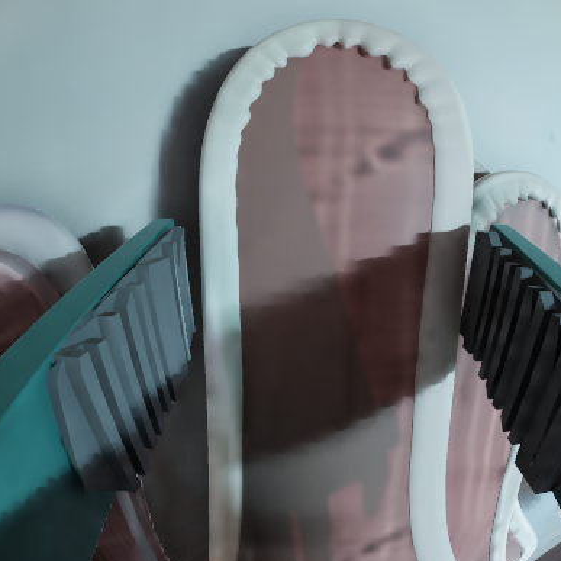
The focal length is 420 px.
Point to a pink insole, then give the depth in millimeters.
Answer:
[318, 484], 81 millimeters

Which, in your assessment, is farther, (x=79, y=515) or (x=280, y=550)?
(x=280, y=550)

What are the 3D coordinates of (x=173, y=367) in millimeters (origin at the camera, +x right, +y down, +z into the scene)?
(-18, 14, 66)

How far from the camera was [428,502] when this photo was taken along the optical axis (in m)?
0.08

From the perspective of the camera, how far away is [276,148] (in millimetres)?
77

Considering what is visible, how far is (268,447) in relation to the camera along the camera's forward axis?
8.3cm

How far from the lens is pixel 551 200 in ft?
0.32

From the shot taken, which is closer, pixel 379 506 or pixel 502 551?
pixel 379 506

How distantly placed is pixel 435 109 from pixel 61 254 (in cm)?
8.3

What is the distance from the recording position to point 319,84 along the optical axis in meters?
0.07

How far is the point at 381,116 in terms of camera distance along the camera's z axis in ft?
0.25

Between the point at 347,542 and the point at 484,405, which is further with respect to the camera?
the point at 484,405

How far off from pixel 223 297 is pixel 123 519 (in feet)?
0.20

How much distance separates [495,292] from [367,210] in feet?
0.09

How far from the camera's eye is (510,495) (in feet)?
0.35

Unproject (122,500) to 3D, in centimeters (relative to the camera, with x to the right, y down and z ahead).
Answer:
(-3.9, 5.3, 8.6)

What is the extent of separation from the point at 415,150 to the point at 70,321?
0.07m

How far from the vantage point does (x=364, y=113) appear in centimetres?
7.6
